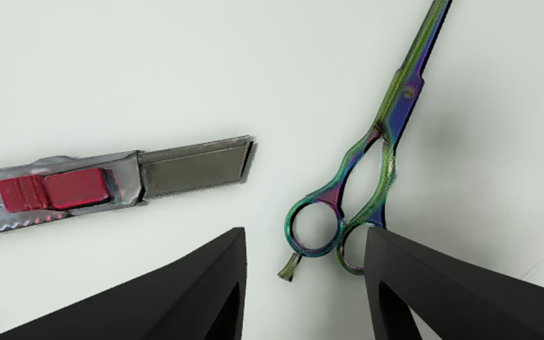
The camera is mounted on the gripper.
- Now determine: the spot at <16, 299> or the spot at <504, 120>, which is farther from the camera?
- the spot at <504, 120>
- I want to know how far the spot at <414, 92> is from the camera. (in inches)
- 6.6 inches
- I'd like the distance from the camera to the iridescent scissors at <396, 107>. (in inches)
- 6.6 inches
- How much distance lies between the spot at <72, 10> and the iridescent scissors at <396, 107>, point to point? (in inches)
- 5.7 inches
